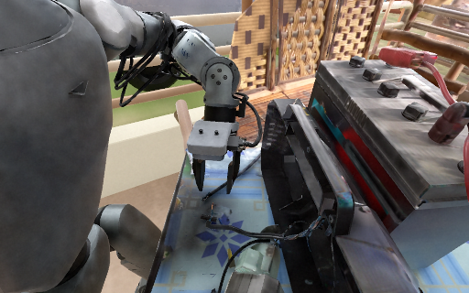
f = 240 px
will need to grip the red clamp near (x=394, y=57), how wide is it
[centimetres]
2.3 cm.
Say the depth of the red clamp near (x=394, y=57).
a: 93.0 cm b: 54.8 cm c: 32.3 cm
c
Not the pixel distance, the real one: how far is the red clamp near (x=394, y=57) from the black cable near (x=249, y=233)?
a: 15.5 cm b: 30.9 cm
b
